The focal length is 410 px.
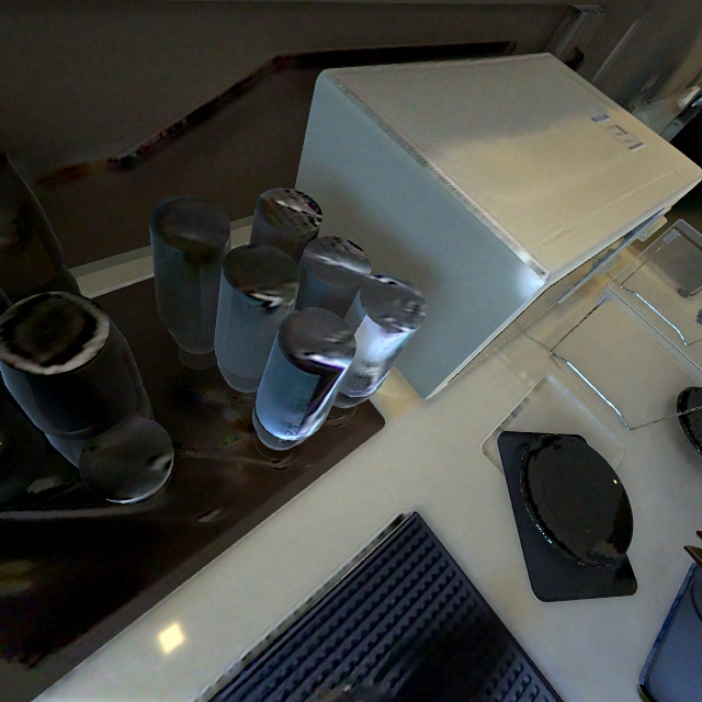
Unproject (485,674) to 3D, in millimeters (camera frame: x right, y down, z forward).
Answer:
(128, 307, 390)

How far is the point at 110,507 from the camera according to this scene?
37.4cm

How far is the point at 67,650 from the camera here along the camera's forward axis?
318 mm

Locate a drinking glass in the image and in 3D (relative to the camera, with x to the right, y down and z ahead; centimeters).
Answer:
(270,441), at (-7.5, 8.4, 38.0)

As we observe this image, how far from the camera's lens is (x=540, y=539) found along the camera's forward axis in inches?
18.93

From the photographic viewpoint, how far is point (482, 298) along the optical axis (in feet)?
1.246

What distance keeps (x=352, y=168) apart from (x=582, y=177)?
247 mm

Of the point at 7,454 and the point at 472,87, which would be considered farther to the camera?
the point at 472,87

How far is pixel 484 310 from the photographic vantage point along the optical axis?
384mm

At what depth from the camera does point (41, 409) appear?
26.5 cm

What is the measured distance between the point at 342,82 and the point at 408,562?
48.7 cm

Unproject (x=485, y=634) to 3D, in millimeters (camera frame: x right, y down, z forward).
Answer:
(134, 282, 408)

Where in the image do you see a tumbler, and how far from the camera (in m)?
[284, 388], 0.303 m

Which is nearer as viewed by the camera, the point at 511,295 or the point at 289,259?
the point at 289,259

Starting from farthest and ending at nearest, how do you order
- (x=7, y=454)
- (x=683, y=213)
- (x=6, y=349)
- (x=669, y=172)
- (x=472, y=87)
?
1. (x=683, y=213)
2. (x=669, y=172)
3. (x=472, y=87)
4. (x=7, y=454)
5. (x=6, y=349)

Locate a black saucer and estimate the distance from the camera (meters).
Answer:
(552,491), 0.505 meters

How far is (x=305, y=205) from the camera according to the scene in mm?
365

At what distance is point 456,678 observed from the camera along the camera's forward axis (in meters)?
0.382

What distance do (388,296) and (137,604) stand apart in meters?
0.332

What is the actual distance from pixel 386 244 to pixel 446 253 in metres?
0.079
